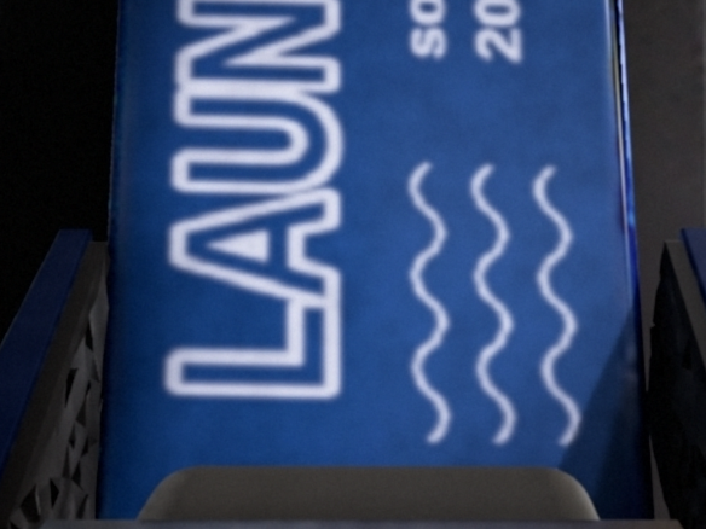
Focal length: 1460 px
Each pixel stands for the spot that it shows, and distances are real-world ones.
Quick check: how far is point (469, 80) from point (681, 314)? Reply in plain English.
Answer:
Close to 39 mm.
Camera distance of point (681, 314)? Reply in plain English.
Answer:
156 mm from the camera.
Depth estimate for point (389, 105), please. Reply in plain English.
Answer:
It's roughly 173 mm from the lens.
